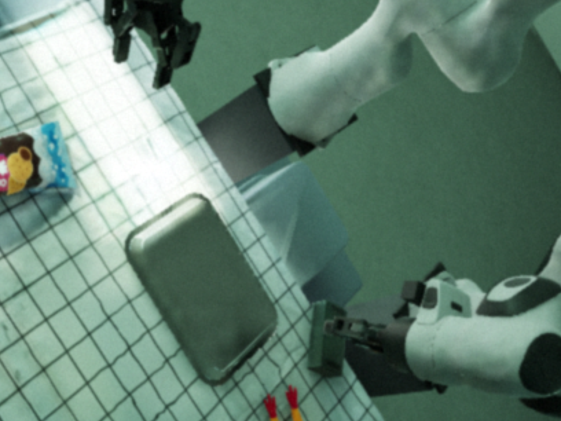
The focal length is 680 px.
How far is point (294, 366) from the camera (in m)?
1.057
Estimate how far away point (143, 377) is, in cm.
90.0
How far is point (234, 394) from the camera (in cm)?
97.4
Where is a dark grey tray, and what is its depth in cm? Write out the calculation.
Location: (206, 256)
Edges: (158, 213), (248, 360)
Span in pixels = √((248 − 158)² + (360 − 213)²) = 172 px
True span ≈ 25.5 cm
Depth = focal length × true span ÷ span in pixels = 680 × 25.5 ÷ 172 = 100.8 cm
